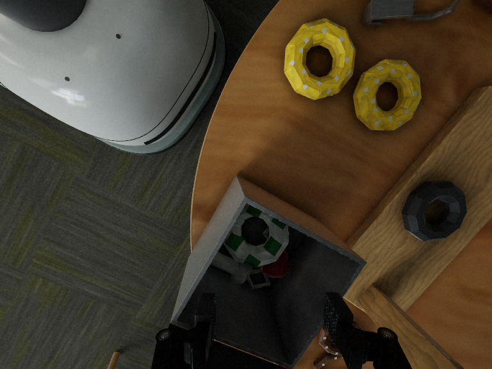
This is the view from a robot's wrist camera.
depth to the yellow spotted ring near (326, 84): 171 millimeters
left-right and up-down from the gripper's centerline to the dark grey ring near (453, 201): 165 millimeters right and 43 millimeters up
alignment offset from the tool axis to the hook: 81 millimeters right and 185 millimeters up
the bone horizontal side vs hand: left
